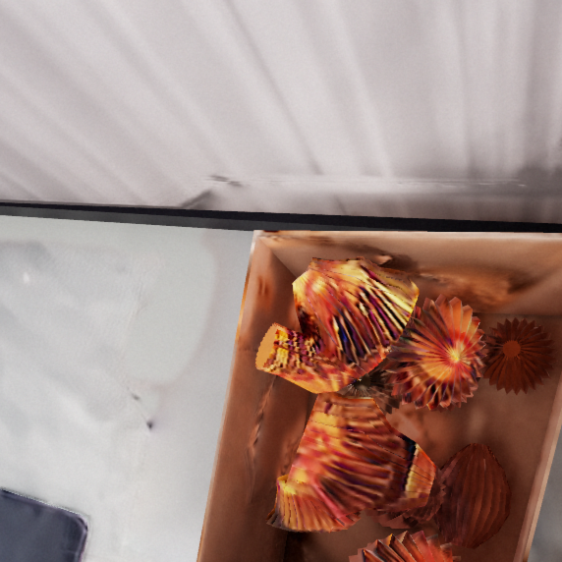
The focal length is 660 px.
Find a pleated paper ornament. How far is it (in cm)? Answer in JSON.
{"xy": [333, 311], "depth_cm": 65.2}
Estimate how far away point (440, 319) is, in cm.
69.6
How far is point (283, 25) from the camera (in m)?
0.590
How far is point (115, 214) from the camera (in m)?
1.108
